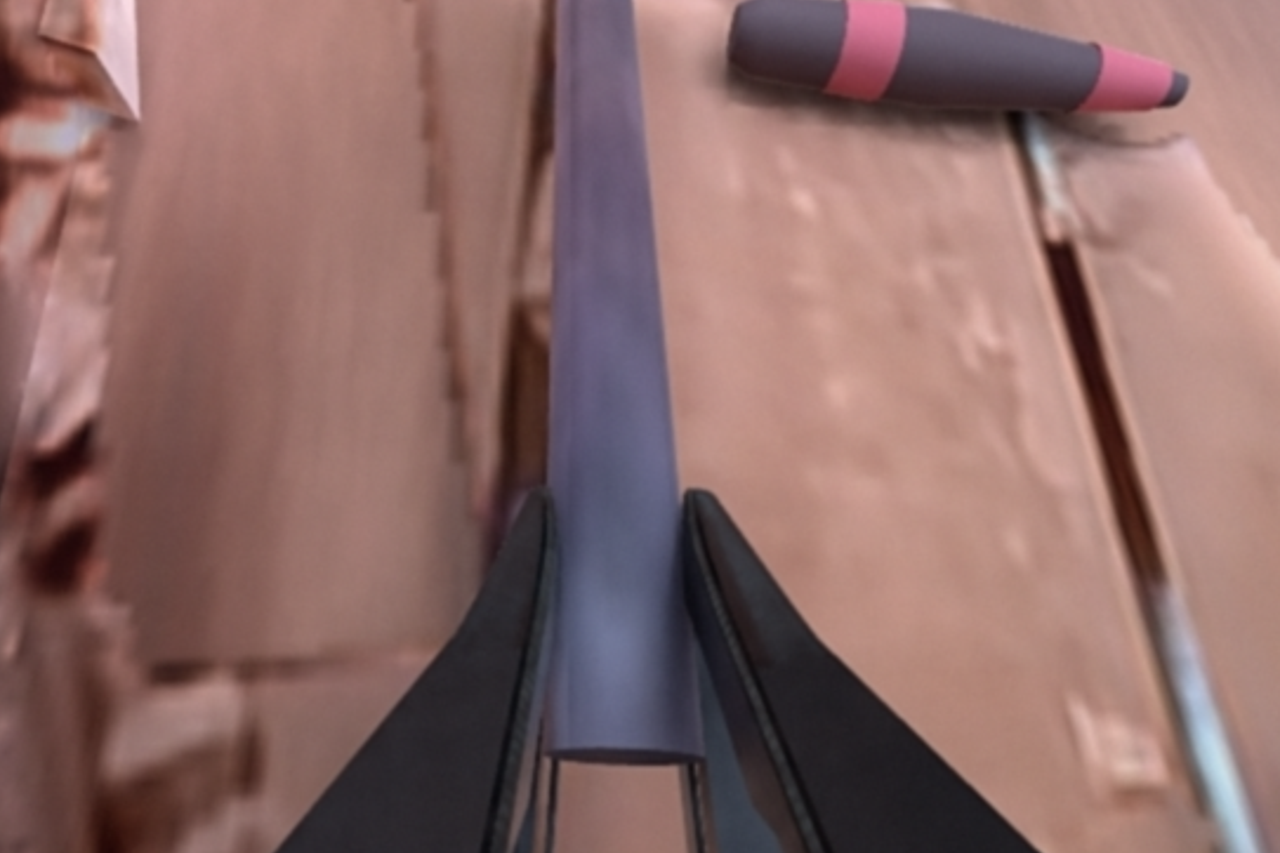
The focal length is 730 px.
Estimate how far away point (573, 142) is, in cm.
14.6
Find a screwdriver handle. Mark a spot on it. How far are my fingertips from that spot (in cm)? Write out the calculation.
Where the fingertips would meet: at (614, 524), depth ≈ 10.9 cm
Screwdriver handle: at (854, 29), depth ≈ 20.8 cm
Forward = object depth − fingertip depth = 20.8 − 10.9 = 9.9 cm
Right of the fingertips ≈ 7.4 cm
Down from the fingertips ≈ -12.0 cm
Total distance = √(forward² + right² + down²) = √(9.9² + 7.4² + (-12.0)²) = 17.2 cm
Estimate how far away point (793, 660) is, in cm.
7.0
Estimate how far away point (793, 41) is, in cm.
21.0
